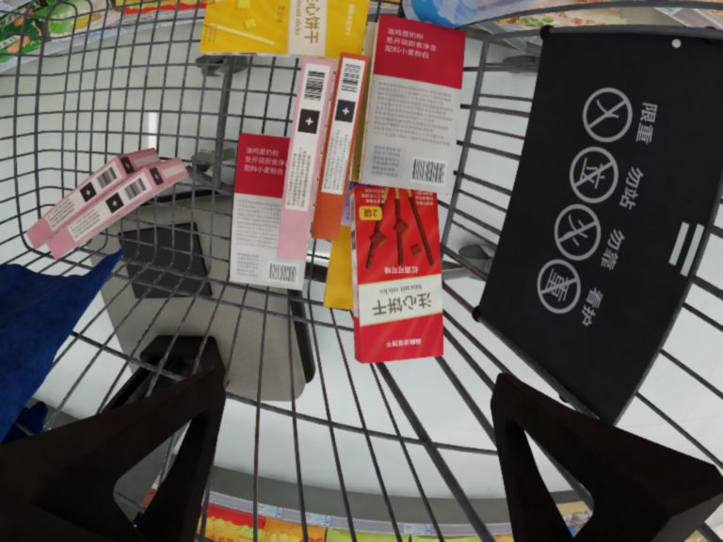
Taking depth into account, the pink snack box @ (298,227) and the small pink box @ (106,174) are 188 millimeters apart.
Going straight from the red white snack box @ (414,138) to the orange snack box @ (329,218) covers 100 millimeters.
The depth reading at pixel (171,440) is 195 millimeters.
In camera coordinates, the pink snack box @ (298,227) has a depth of 284 millimeters.
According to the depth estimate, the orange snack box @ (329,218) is 307 millimeters from the camera.
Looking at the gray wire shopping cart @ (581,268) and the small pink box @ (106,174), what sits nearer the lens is the gray wire shopping cart.
